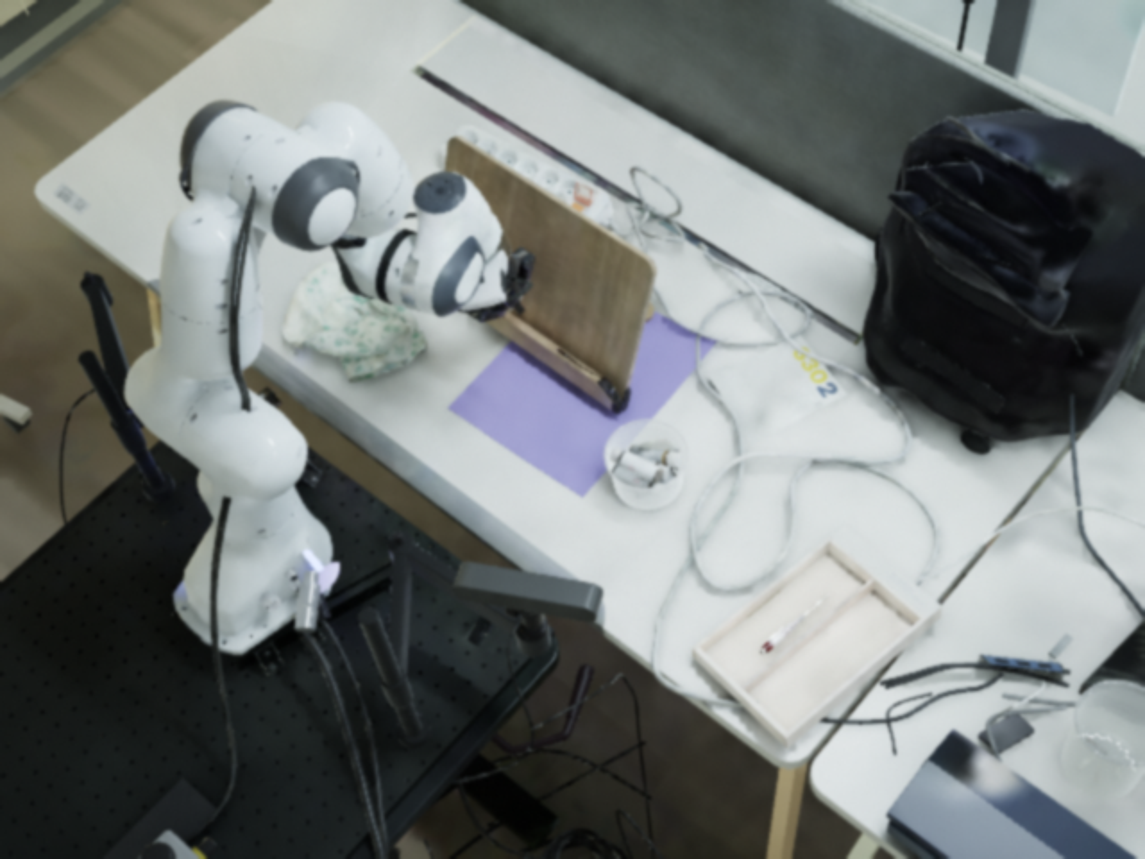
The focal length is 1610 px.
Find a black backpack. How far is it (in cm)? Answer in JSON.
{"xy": [992, 233], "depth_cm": 202.2}
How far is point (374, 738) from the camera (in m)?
2.09
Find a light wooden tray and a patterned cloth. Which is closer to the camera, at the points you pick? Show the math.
Light wooden tray: pixel (845, 637), depth ≈ 214.3 cm
Patterned cloth: pixel (360, 340), depth ≈ 244.5 cm
Compare the depths: 214.3 < 244.5
Closer to the camera: light wooden tray
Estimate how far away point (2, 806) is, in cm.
208.0
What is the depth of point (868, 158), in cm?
242.1
